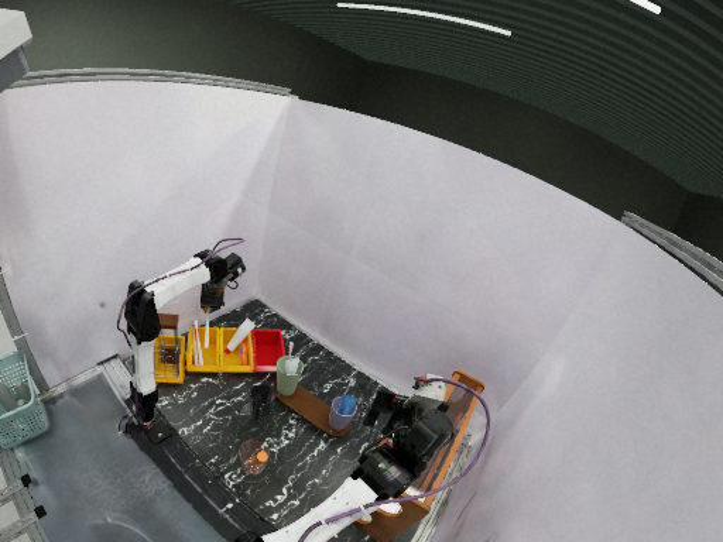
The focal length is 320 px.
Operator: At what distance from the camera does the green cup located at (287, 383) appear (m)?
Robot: 0.97 m
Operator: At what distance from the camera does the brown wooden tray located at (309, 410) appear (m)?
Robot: 1.00 m
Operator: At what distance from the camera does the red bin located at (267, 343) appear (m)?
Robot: 1.23 m
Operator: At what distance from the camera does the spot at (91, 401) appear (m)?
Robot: 0.72 m
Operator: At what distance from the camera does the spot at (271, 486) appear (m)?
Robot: 0.74 m
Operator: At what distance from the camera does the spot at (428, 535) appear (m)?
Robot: 0.74 m
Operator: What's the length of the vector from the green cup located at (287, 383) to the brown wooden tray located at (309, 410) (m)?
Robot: 0.13 m
